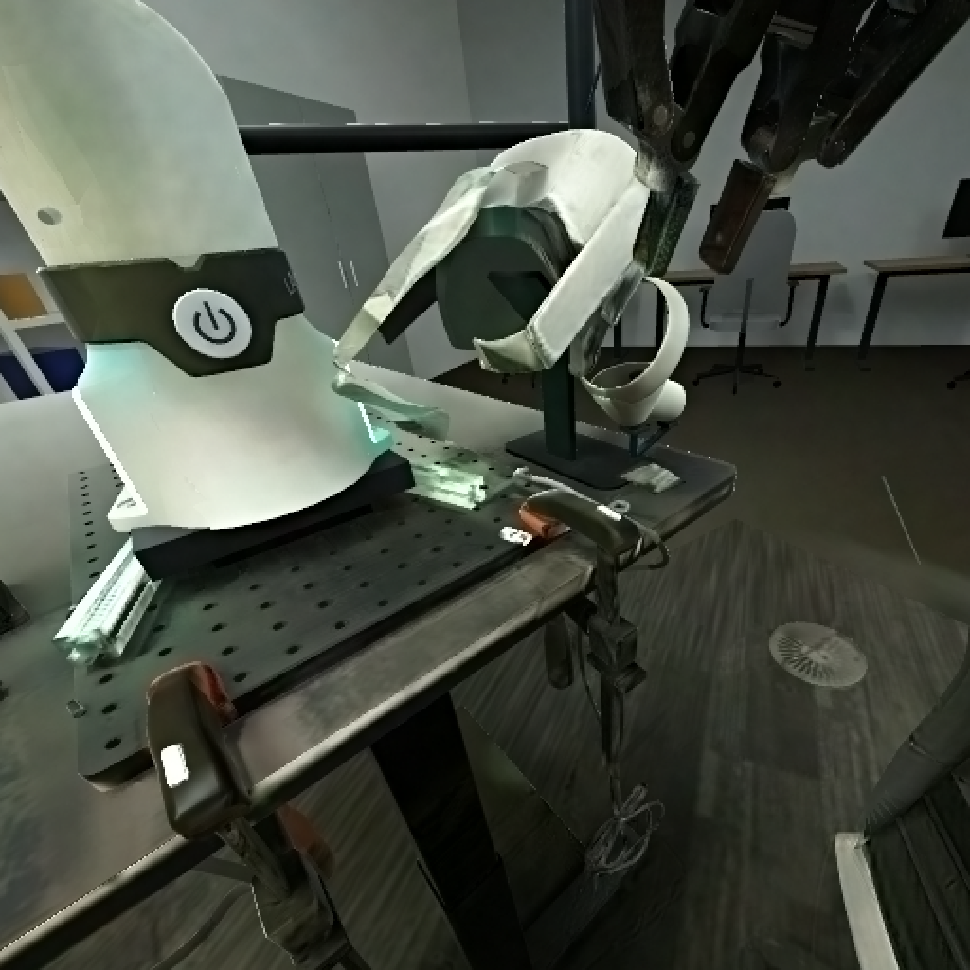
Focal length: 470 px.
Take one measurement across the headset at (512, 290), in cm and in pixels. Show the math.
Physical span ~ 13.1 cm
Edge pixels: (422, 227), (600, 351)
Span in the image = sqrt((600 - 422)**2 + (351 - 227)**2) = 217 px
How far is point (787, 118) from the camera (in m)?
0.166
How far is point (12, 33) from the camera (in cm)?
17.9
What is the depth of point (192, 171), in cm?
22.3
